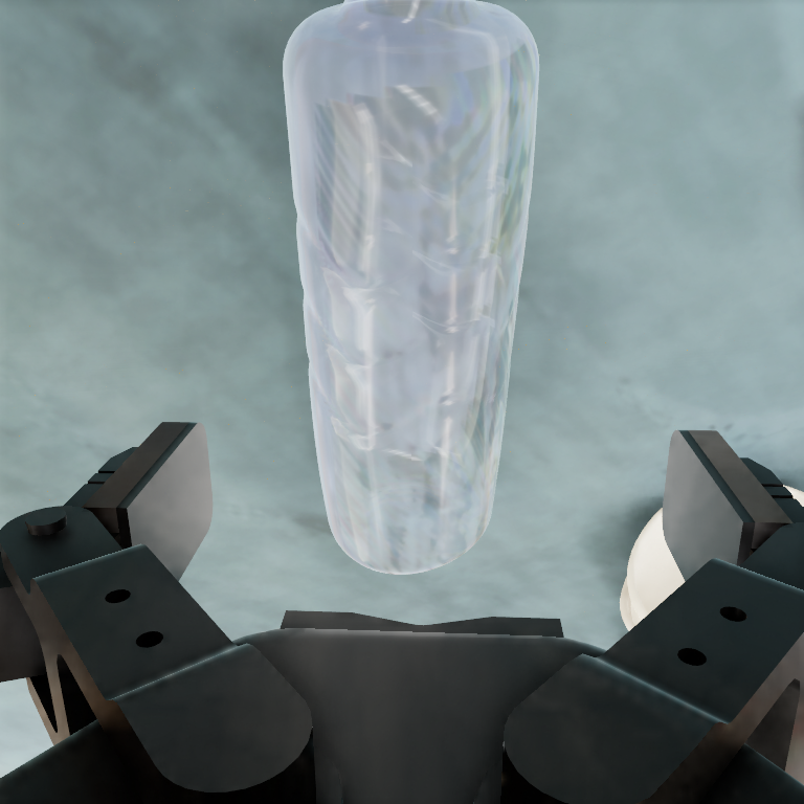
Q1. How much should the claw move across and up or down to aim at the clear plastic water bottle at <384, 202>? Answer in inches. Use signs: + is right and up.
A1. -0.5, 1.8

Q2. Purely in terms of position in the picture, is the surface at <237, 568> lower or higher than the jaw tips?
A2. Lower.

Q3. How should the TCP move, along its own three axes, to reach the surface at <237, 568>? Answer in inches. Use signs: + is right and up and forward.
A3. -3.3, -4.6, 5.6

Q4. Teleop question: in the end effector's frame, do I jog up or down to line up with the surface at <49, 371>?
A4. down

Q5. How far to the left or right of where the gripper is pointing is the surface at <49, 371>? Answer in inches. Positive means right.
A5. -5.2

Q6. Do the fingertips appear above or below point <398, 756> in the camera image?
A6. Above.

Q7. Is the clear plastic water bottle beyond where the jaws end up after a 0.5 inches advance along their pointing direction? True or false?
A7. True.

